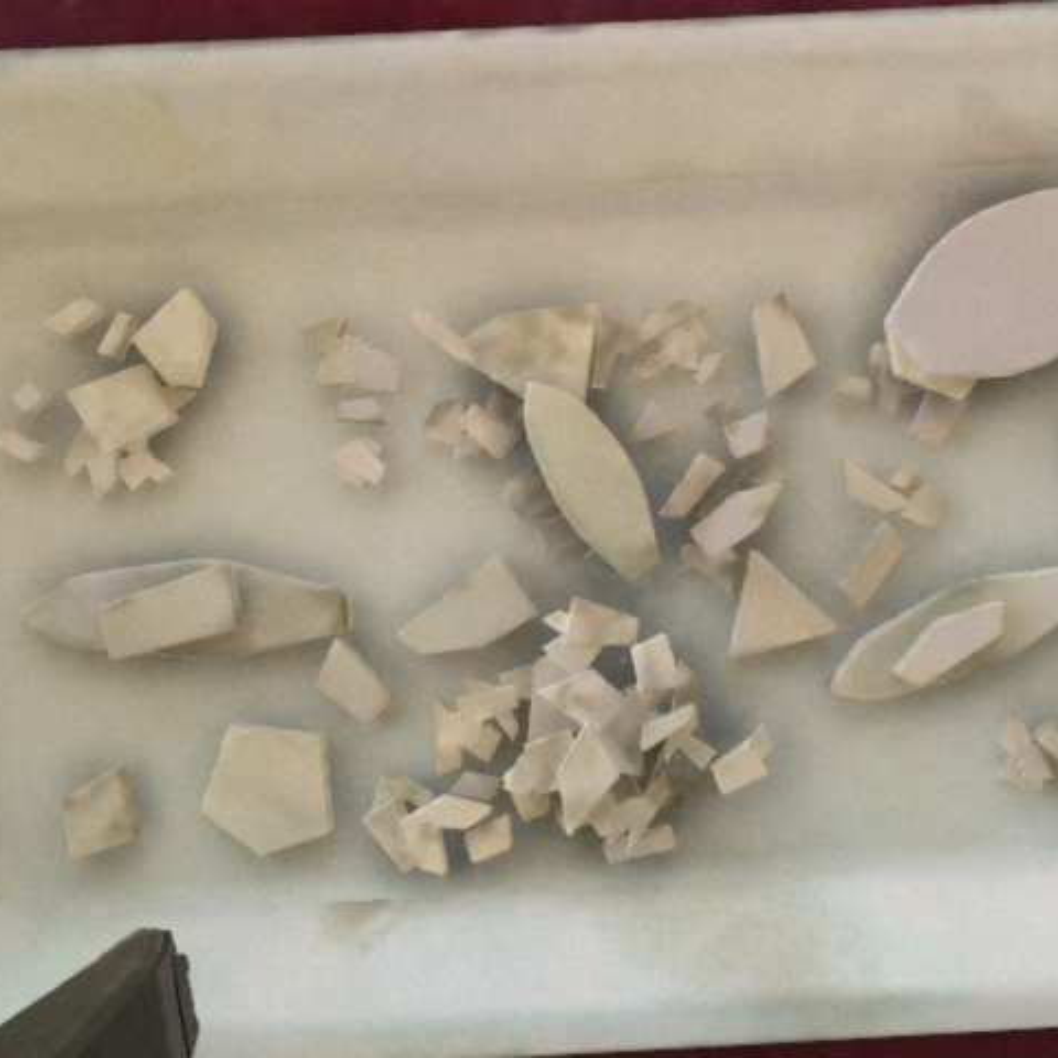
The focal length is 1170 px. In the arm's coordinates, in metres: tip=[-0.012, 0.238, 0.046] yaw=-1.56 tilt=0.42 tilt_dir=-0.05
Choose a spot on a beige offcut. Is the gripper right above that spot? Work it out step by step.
Beige offcut: at (986, 618)
Where the gripper would land: (641, 753)
Gap right in the image: about 0.054 m
Gap up in the image: about 0.022 m
Image right, in the arm's axes = (cos(yaw), sin(yaw)) = (cos(-1.56), sin(-1.56)) = (0.011, -1.000)
Image up, in the arm's axes = (-sin(yaw), cos(yaw)) = (1.000, 0.011)
Move = gap right * image right + gap up * image up = 0.054 * (0.011, -1.000) + 0.022 * (1.000, 0.011) = (0.023, -0.054) m
New position = tip + move = (-0.012, 0.238) + (0.023, -0.054) = (0.011, 0.184) m
Length of the move = sqrt(0.023^2 + (-0.054)^2) = 0.059 m
Lined up (within 0.02 m)? 0.059 >= 0.02, so no
